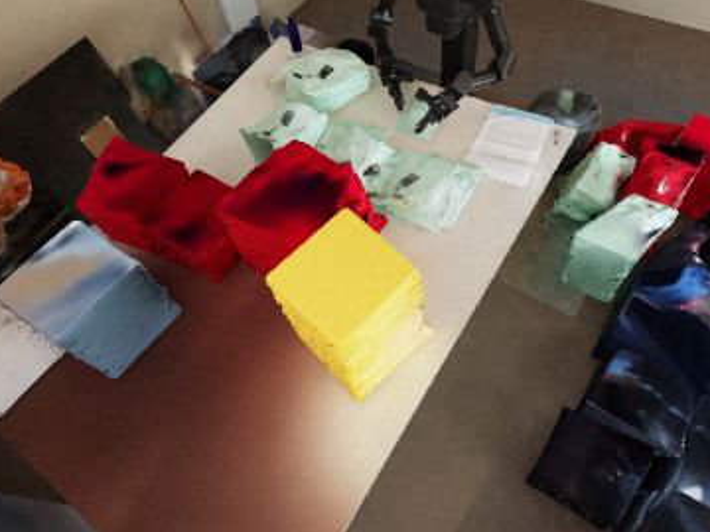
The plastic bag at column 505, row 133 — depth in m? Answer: 2.44 m
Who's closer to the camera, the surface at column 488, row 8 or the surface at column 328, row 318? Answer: The surface at column 328, row 318
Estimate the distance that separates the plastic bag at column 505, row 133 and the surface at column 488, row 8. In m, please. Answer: 0.55 m
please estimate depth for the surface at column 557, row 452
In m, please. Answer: 2.27 m
